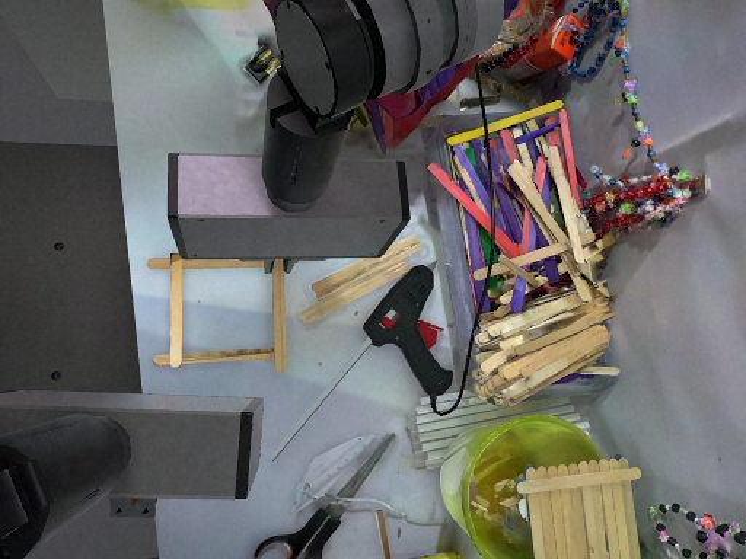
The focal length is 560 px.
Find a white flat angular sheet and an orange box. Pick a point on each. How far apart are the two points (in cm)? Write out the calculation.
White flat angular sheet: pixel (322, 470), depth ≈ 53.4 cm
Orange box: pixel (547, 56), depth ≈ 56.3 cm
Gap across the image ≈ 46.7 cm
Depth gap = 56.3 − 53.4 = 2.9 cm
Total distance = √(gap across the image² + depth gap²) = √(46.7² + 2.9²) = 46.8 cm
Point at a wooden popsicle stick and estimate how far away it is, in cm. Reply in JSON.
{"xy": [280, 312], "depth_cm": 50.6}
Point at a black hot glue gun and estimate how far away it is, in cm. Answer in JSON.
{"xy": [414, 291], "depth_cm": 55.8}
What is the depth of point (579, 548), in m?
0.477
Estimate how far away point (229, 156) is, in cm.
35.3
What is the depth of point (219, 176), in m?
0.347
